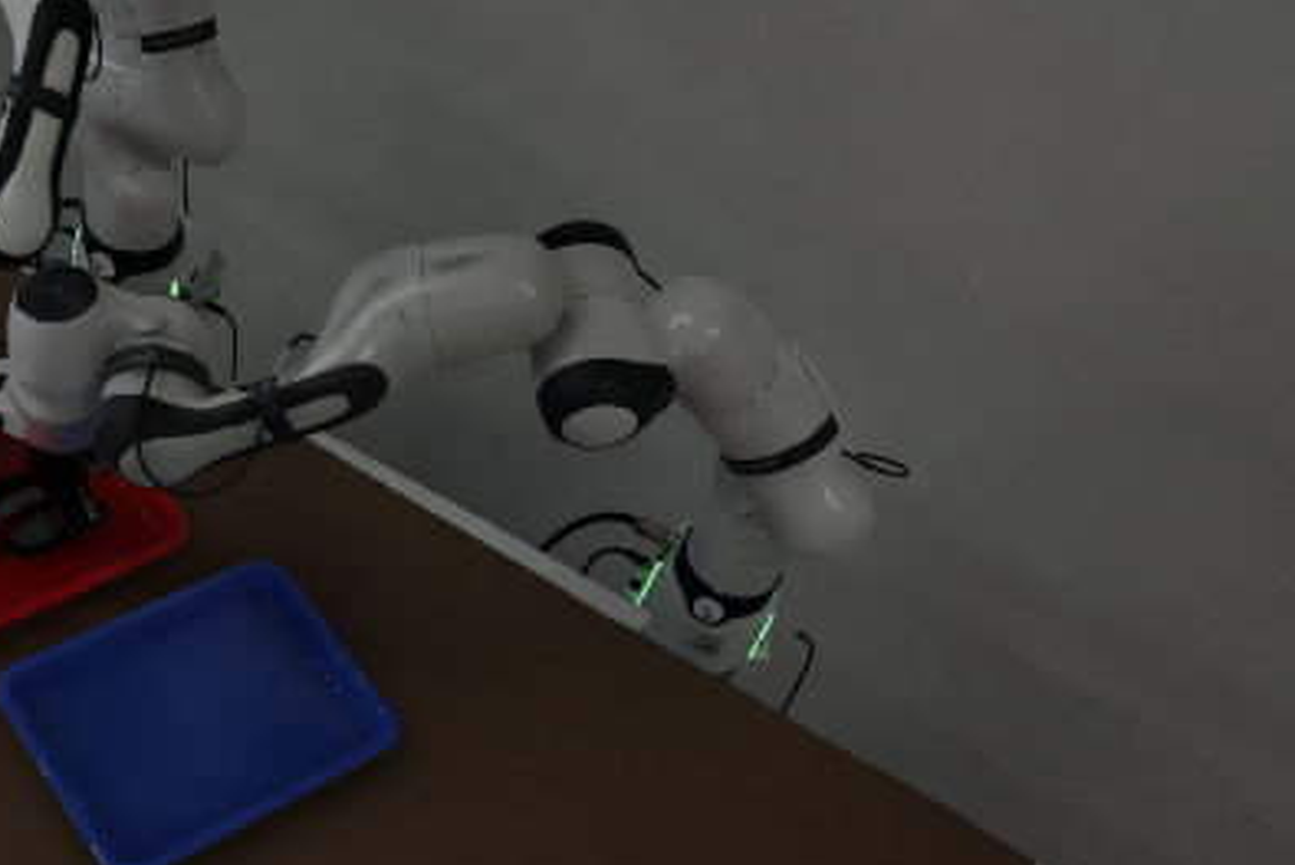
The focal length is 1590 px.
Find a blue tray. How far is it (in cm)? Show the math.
Position in the image: (195, 751)
Endpoints: (49, 787), (334, 636)
Apparent size = √((334 - 49)² + (787 - 636)²) = 323 px
Physical size ≈ 33.1 cm
Distance from the camera = focal length · physical size / apparent size = 1590 · 33.1 / 323 = 162.9 cm
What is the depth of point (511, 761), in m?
1.64
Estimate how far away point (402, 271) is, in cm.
135.9
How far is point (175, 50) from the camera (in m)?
1.69
